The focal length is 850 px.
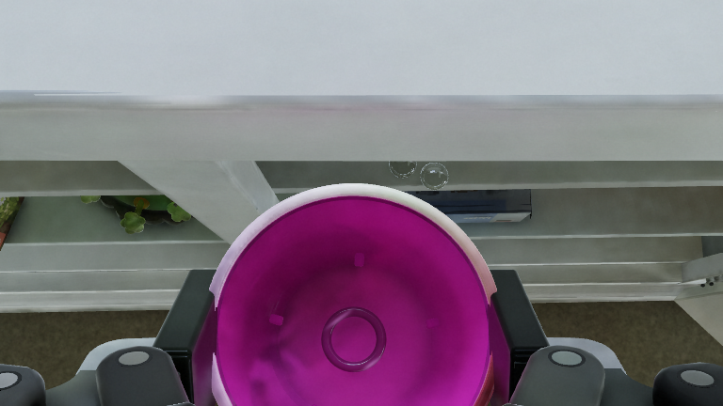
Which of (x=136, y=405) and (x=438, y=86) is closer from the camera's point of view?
(x=136, y=405)

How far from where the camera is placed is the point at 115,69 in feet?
0.676

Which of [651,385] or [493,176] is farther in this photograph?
[651,385]

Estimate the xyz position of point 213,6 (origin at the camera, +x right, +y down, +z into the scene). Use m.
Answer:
(-0.036, -0.048, 0.208)

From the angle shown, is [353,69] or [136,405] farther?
[353,69]

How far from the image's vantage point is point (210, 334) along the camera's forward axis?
159 millimetres

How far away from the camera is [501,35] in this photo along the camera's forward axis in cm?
20.7

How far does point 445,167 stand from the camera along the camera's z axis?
0.598 m

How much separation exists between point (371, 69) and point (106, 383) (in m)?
0.107

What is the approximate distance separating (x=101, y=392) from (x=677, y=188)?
84.4 cm

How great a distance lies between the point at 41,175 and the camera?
0.599 meters

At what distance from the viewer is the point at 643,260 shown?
1157mm

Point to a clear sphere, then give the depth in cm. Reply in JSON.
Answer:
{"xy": [438, 179], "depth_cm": 58.8}

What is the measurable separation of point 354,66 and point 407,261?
5.0cm

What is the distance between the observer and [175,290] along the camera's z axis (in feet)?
3.924

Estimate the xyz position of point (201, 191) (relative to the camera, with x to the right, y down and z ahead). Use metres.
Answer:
(-0.085, -0.006, 0.450)

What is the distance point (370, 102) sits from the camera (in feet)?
0.672

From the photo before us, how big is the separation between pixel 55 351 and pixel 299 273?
1168mm
